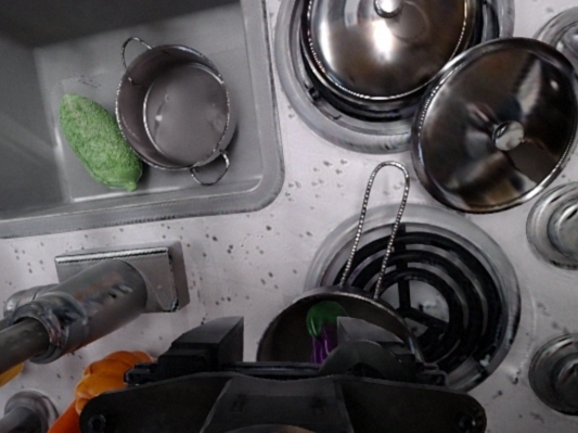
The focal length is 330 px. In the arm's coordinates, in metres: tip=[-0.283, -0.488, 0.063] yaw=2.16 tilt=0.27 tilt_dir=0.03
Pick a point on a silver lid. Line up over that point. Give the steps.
Silver lid: pixel (493, 141)
Spot straight below the gripper: (305, 295)
Gap right in the image: about 0.098 m
Gap up in the image: about 0.091 m
Image right, in the arm's axes = (cos(yaw), sin(yaw)) = (cos(2.16), sin(2.16)) = (-0.556, 0.831)
Image up, in the arm's axes = (-sin(yaw), cos(yaw)) = (-0.831, -0.556)
Move = gap right * image right + gap up * image up = 0.098 * (-0.556, 0.831) + 0.091 * (-0.831, -0.556) = (-0.130, 0.031) m
New position = tip + move = (-0.283, -0.488) + (-0.130, 0.031) = (-0.413, -0.457) m
Distance to move = sqrt((-0.130)^2 + 0.031^2) = 0.134 m
Lined up already (within 0.02 m)? 0.134 >= 0.02, so no
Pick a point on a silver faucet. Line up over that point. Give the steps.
Silver faucet: pixel (123, 289)
Spot straight below the gripper: (305, 295)
Gap right in the image: about -0.111 m
Gap up in the image: about 0.003 m
Image right, in the arm's axes = (cos(yaw), sin(yaw)) = (cos(2.16), sin(2.16)) = (-0.556, 0.831)
Image up, in the arm's axes = (-sin(yaw), cos(yaw)) = (-0.831, -0.556)
Move = gap right * image right + gap up * image up = -0.111 * (-0.556, 0.831) + 0.003 * (-0.831, -0.556) = (0.059, -0.094) m
New position = tip + move = (-0.283, -0.488) + (0.059, -0.094) = (-0.224, -0.582) m
Distance to move = sqrt(0.059^2 + (-0.094)^2) = 0.111 m
Lined up already (within 0.02 m)? 0.111 >= 0.02, so no
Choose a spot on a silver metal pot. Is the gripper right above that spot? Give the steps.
Silver metal pot: pixel (182, 107)
Spot straight below the gripper: (305, 295)
Gap right in the image: about -0.119 m
Gap up in the image: about 0.129 m
Image right, in the arm's axes = (cos(yaw), sin(yaw)) = (cos(2.16), sin(2.16)) = (-0.556, 0.831)
Image up, in the arm's axes = (-sin(yaw), cos(yaw)) = (-0.831, -0.556)
Move = gap right * image right + gap up * image up = -0.119 * (-0.556, 0.831) + 0.129 * (-0.831, -0.556) = (-0.041, -0.171) m
New position = tip + move = (-0.283, -0.488) + (-0.041, -0.171) = (-0.324, -0.659) m
Distance to move = sqrt((-0.041)^2 + (-0.171)^2) = 0.176 m
Lined up (within 0.02 m)? 0.176 >= 0.02, so no
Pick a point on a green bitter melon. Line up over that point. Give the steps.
Green bitter melon: pixel (84, 115)
Spot straight below the gripper: (305, 295)
Gap right in the image: about -0.183 m
Gap up in the image: about 0.118 m
Image right, in the arm's axes = (cos(yaw), sin(yaw)) = (cos(2.16), sin(2.16)) = (-0.556, 0.831)
Image up, in the arm's axes = (-sin(yaw), cos(yaw)) = (-0.831, -0.556)
Move = gap right * image right + gap up * image up = -0.183 * (-0.556, 0.831) + 0.118 * (-0.831, -0.556) = (0.004, -0.218) m
New position = tip + move = (-0.283, -0.488) + (0.004, -0.218) = (-0.279, -0.706) m
Distance to move = sqrt(0.004^2 + (-0.218)^2) = 0.218 m
Lined up already (within 0.02 m)? 0.218 >= 0.02, so no
